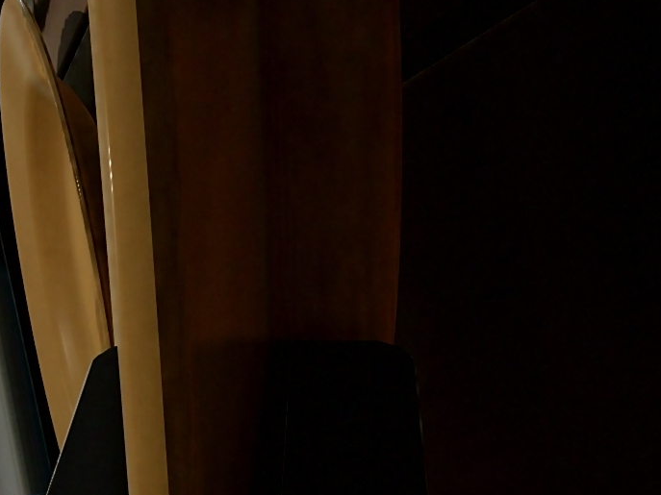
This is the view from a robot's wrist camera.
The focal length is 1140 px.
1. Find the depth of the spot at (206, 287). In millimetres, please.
44 mm
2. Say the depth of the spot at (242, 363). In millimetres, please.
55 mm
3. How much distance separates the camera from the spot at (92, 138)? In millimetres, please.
402 mm
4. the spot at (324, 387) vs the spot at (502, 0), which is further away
the spot at (502, 0)
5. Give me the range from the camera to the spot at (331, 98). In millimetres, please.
72 mm
